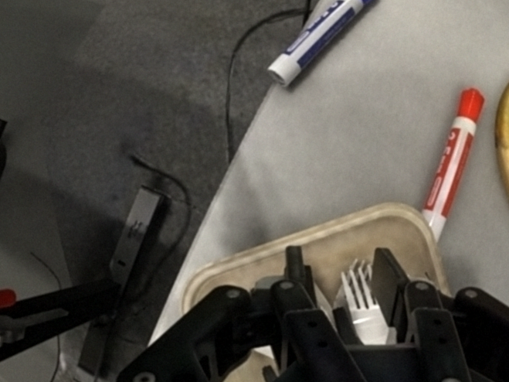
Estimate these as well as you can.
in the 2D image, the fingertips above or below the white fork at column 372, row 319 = above
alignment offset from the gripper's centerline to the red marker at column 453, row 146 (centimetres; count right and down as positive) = (9, -5)
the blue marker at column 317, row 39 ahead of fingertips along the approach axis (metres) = 0.11
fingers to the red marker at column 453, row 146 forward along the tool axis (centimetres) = 8
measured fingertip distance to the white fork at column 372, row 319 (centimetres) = 8
